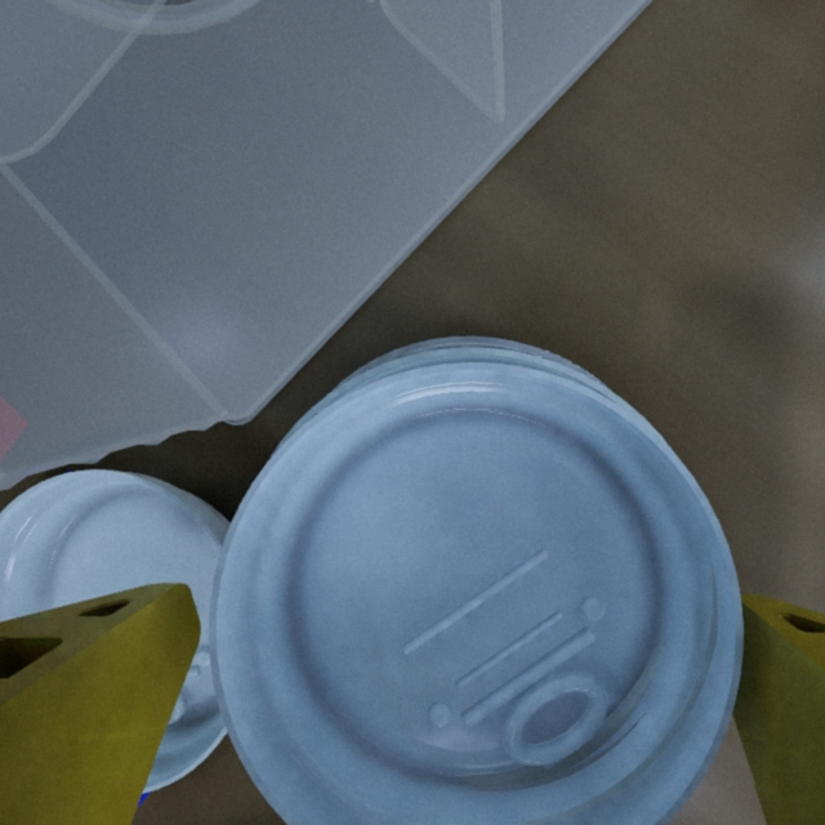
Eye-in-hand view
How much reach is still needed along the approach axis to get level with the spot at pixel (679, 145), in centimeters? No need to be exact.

8

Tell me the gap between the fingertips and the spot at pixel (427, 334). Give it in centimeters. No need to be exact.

7

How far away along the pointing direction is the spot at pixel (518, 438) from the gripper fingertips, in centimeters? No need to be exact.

2

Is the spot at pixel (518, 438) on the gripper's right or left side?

right

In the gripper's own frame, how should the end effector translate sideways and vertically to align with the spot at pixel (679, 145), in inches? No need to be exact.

right: 2; up: 3

